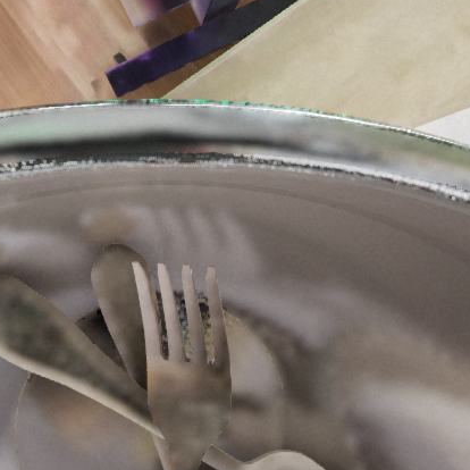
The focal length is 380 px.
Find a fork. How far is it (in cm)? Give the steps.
Location: (194, 397)
Endpoints: (148, 408), (231, 399)
Apparent size = √((231 − 148)² + (408 − 399)²) = 83 px
True size ≈ 2.6 cm
Depth = focal length × true size / apparent size = 380 × 2.6 / 83 = 11.9 cm
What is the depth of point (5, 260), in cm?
12.7
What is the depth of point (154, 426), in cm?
13.8
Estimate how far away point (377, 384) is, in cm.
15.6
